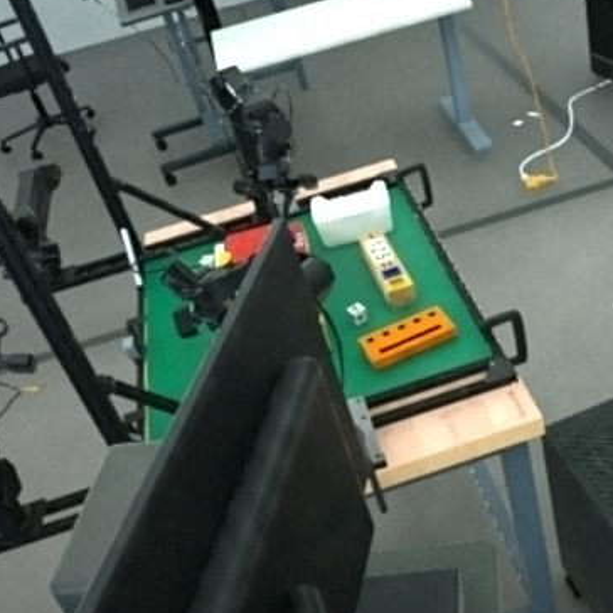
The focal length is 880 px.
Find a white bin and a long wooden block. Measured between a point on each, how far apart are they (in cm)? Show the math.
White bin: at (330, 223), depth ~ 219.0 cm
Long wooden block: at (391, 277), depth ~ 198.6 cm
Offset across the image ~ 21.6 cm
Depth offset = 219.0 - 198.6 = 20.4 cm
Total distance = sqrt(offset across the image**2 + depth offset**2) = sqrt(21.6**2 + 20.4**2) = 29.7 cm
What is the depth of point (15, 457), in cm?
315.8
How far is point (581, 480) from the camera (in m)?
1.864
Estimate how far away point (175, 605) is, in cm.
67.6
